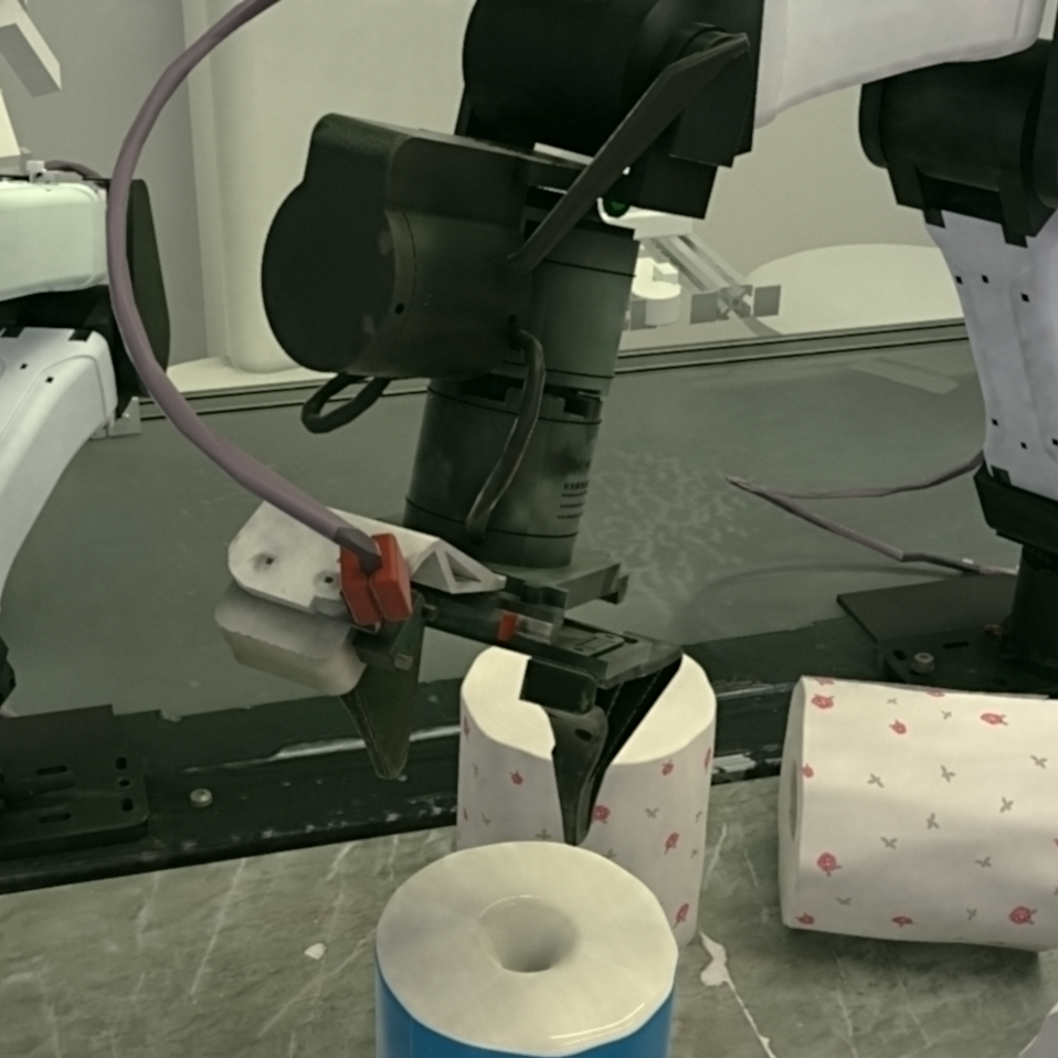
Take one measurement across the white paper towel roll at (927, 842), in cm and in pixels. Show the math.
True span ~ 10.9 cm
Edge pixels: (919, 940), (941, 689)
Span in pixels = sqrt((941 - 919)**2 + (940 - 689)**2) = 252 px
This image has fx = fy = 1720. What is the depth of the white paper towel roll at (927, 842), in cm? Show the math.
Distance from the camera = focal length * true span / span in pixels = 1720 * 10.9 / 252 = 74.4 cm
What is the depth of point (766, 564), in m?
1.07
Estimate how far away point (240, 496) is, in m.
1.17
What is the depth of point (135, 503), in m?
1.17
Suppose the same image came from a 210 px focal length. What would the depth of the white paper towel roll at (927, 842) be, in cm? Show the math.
Distance from the camera = focal length * true span / span in pixels = 210 * 10.9 / 252 = 9.1 cm
